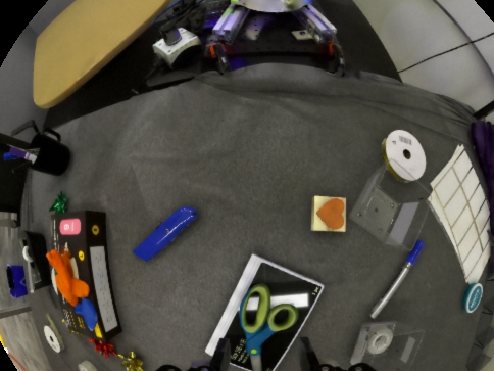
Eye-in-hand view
You point straight at the clear container at <382, 211> after moving 203 millimeters right and 114 millimeters up.
The distance from the fingertips to the black glove box at <93, 242> is 329 millimeters.
The horizontal and vertical correction to target the spot at <126, 246> is 244 millimeters left and 50 millimeters up.
Before approaching the spot at <322, 261>, the arm must first move 92 millimeters right and 37 millimeters up.
The along-axis distance from the fingertips to the spot at <272, 187> works out to 170 millimeters.
Counting only the direction the gripper points, the clear container at <382, 211> is ahead of the jaw tips by 163 millimeters.
